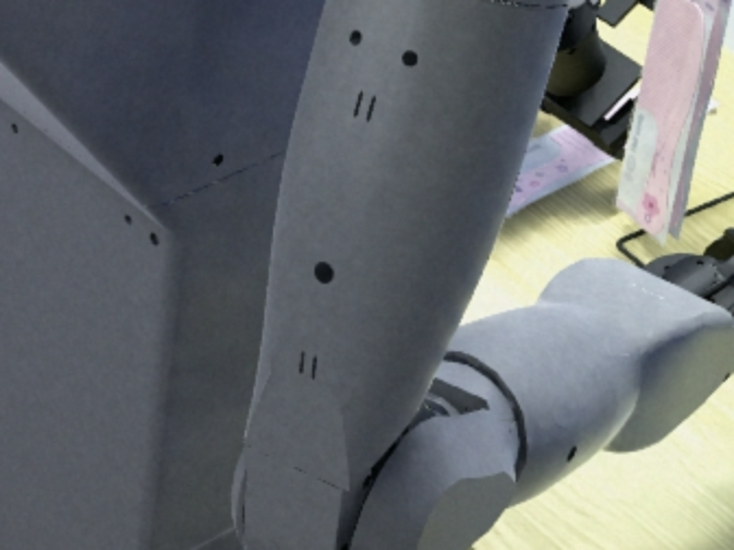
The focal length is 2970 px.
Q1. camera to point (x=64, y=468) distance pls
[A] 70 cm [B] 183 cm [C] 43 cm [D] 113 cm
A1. B

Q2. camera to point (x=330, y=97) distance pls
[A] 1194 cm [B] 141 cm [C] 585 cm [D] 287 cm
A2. B

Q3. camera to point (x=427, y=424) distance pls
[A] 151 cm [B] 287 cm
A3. A

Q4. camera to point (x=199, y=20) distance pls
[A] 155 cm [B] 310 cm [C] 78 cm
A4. A

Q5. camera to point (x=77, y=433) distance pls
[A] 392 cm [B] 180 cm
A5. B

